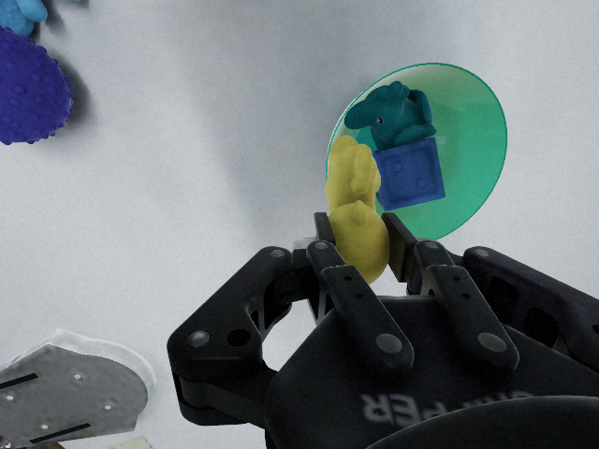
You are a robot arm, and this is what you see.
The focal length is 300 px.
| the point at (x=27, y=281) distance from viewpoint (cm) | 35.4 |
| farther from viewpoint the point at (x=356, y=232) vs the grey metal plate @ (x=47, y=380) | grey metal plate @ (x=47, y=380) |
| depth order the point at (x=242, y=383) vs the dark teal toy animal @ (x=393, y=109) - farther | dark teal toy animal @ (x=393, y=109) |
